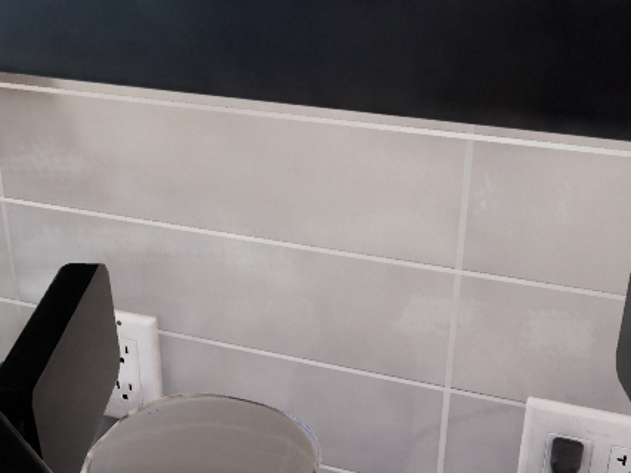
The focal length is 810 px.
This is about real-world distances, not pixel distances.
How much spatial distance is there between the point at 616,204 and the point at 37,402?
19.64 inches

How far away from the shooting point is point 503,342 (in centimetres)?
60.5

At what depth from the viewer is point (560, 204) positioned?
552 mm

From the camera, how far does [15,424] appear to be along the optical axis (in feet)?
0.327

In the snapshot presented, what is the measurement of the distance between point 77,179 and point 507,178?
355 millimetres

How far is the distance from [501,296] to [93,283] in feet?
1.630

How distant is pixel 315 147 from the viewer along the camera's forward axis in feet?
1.965

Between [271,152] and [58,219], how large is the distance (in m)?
0.216

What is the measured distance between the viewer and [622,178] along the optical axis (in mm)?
532

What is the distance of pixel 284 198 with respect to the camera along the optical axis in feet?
2.048

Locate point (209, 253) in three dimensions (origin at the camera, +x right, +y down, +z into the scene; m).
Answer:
(-0.087, 0.014, 0.666)

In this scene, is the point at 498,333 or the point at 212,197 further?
the point at 212,197

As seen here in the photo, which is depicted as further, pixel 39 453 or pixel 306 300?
pixel 306 300

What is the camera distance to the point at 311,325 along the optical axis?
2.161 feet

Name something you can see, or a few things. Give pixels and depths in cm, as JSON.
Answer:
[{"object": "electrical plug", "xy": [569, 450], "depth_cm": 59.5}]

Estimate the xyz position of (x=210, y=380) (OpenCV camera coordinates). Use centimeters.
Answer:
(-9.2, 12.6, 71.5)

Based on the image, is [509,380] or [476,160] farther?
[509,380]

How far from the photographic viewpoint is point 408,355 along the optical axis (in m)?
0.638
